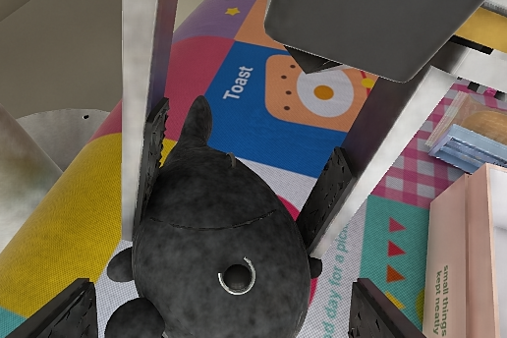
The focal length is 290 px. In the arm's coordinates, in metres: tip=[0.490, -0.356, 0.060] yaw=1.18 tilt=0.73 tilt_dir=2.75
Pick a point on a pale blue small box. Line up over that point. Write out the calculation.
Pale blue small box: pixel (455, 146)
Going straight down, the gripper lands at: (226, 321)
Gap right in the picture ≈ 0.212 m
Gap up in the picture ≈ 0.162 m
Picture right, in the arm's axes = (cos(yaw), sin(yaw)) = (cos(1.18), sin(1.18)) = (0.381, 0.925)
Picture up, in the arm's axes = (-sin(yaw), cos(yaw)) = (-0.925, 0.381)
Move = gap right × picture right + gap up × picture up = 0.212 × (0.381, 0.925) + 0.162 × (-0.925, 0.381) = (-0.069, 0.258) m
New position = tip + move = (0.490, -0.356) + (-0.069, 0.258) = (0.421, -0.098) m
Distance to move = √((-0.069)² + 0.258²) = 0.267 m
Lined up to begin with (within 0.02 m)? 0.267 ≥ 0.02, so no
